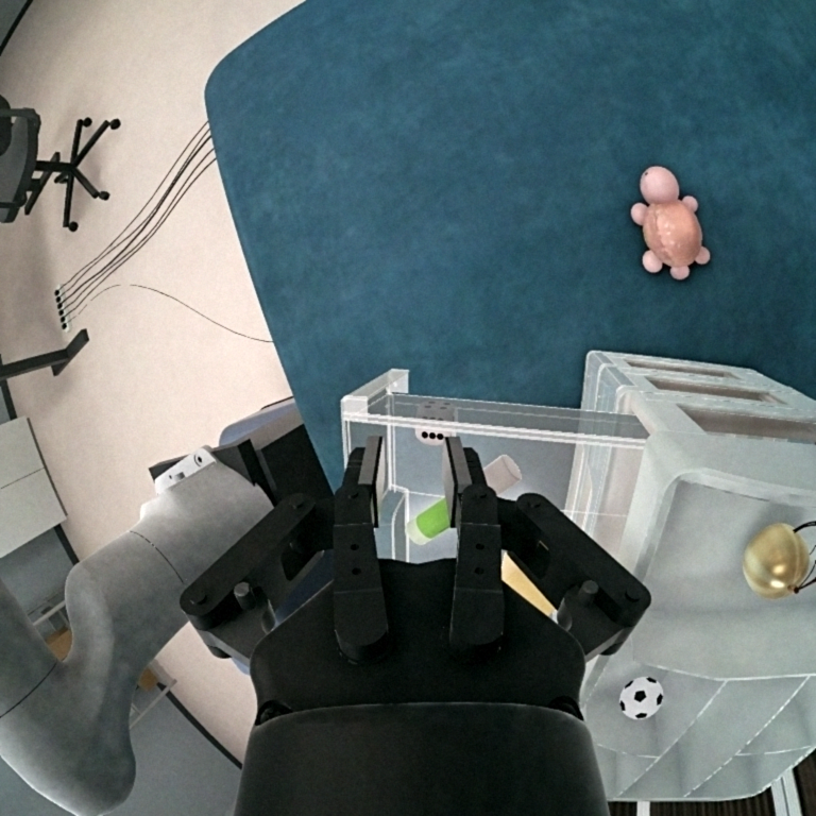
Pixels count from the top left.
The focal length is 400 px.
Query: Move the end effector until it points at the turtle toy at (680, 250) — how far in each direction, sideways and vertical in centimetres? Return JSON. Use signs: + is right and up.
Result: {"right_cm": 19.2, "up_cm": 9.9}
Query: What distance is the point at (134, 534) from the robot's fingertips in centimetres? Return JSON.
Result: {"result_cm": 30.5}
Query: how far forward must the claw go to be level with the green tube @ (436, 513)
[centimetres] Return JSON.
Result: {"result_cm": 1.4}
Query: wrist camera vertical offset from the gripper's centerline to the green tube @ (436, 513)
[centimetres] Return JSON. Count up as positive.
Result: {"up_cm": -4.3}
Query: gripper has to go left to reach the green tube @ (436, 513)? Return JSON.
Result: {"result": false}
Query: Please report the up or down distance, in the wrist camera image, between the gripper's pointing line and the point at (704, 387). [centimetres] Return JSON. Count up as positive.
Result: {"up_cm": 1.7}
